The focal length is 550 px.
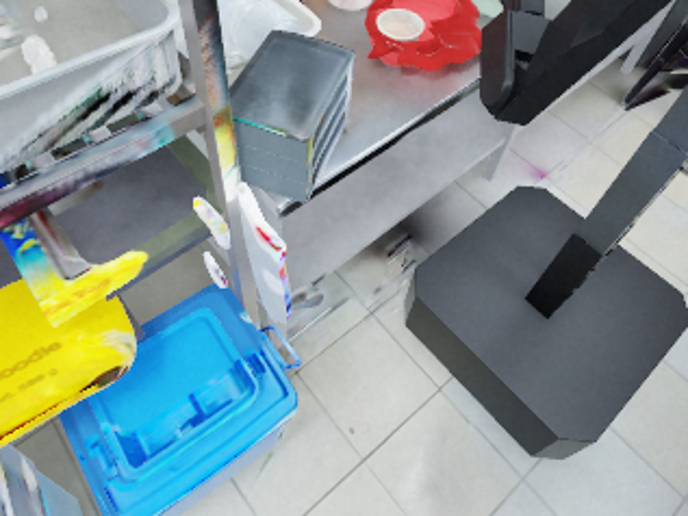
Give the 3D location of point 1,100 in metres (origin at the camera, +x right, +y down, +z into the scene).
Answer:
(-0.381, -0.175, 0.579)

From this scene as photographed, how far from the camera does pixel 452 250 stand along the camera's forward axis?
64.82 inches

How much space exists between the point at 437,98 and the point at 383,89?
112mm

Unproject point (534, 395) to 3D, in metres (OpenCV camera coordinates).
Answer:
(0.478, 0.336, 1.454)

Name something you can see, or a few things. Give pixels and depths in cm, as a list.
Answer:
- red bag [454, 24]: 115.5 cm
- stacked drawer box [313, 83]: 86.1 cm
- blue plastic crate [159, 421]: 115.2 cm

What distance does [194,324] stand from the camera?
1251mm

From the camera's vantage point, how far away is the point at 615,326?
1.562m

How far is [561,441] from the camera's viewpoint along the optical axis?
56.06 inches

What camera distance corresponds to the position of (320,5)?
1218mm

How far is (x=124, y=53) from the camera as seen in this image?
634mm

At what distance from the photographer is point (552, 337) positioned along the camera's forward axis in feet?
5.032

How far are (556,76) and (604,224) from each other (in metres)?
0.485

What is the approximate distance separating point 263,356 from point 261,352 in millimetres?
12

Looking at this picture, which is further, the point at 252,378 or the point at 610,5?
the point at 252,378

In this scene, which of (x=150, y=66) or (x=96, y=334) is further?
(x=96, y=334)

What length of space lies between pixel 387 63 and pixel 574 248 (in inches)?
24.38

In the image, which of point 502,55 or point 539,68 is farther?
point 502,55

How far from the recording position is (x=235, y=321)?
1.266 metres
